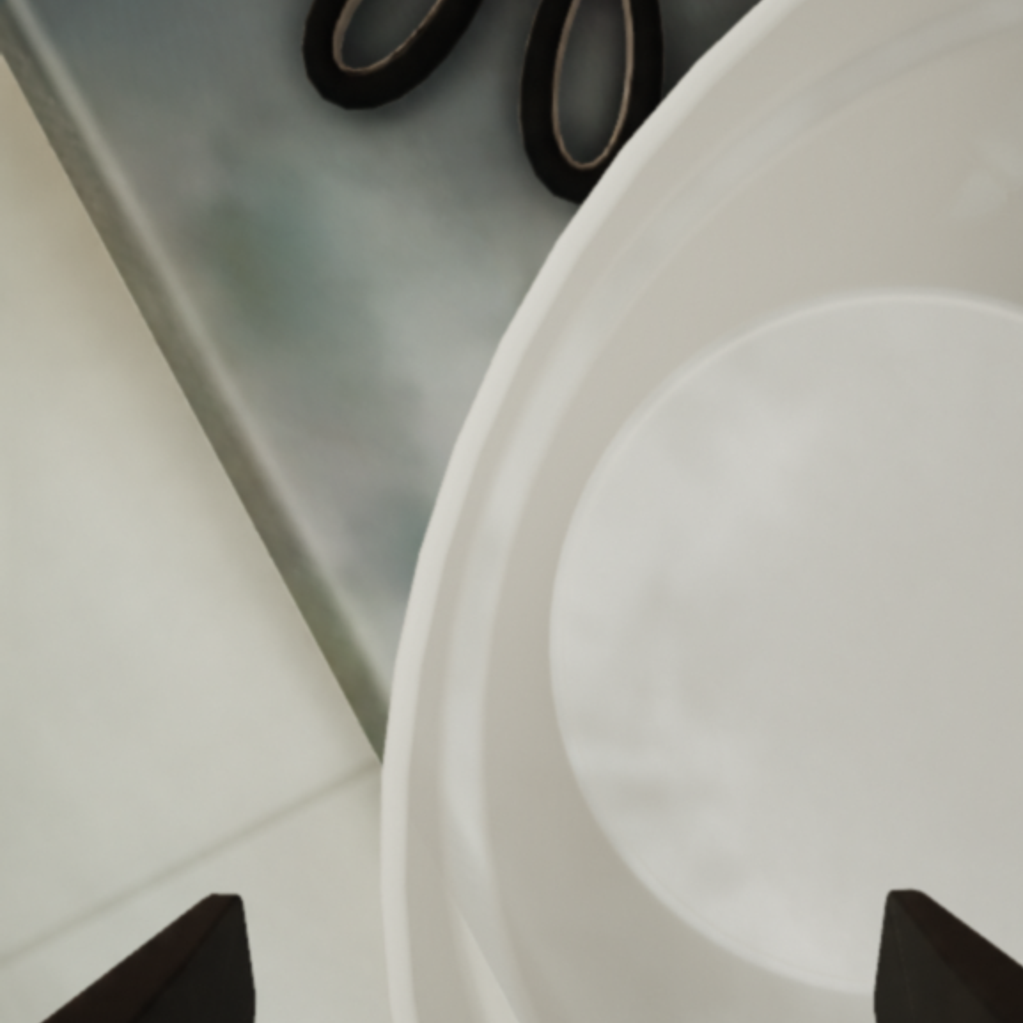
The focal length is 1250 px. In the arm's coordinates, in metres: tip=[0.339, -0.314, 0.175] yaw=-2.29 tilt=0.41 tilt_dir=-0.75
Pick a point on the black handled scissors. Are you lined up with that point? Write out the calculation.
Black handled scissors: at (639, 57)
Going straight down, the gripper lands at: (551, 650)
Error right in the picture ~ 0.028 m
Error up in the picture ~ 0.172 m
Picture right, in the arm's axes = (cos(yaw), sin(yaw)) = (cos(-2.29), sin(-2.29)) = (-0.659, -0.752)
Picture up, in the arm's axes = (-sin(yaw), cos(yaw)) = (0.752, -0.659)
Move = error right * picture right + error up * picture up = 0.028 * (-0.659, -0.752) + 0.172 * (0.752, -0.659) = (0.111, -0.134) m
New position = tip + move = (0.339, -0.314) + (0.111, -0.134) = (0.450, -0.448) m
Distance to move = sqrt(0.111**2 + (-0.134)**2) = 0.174 m
Lined up (within 0.02 m)? 0.174 >= 0.02, so no
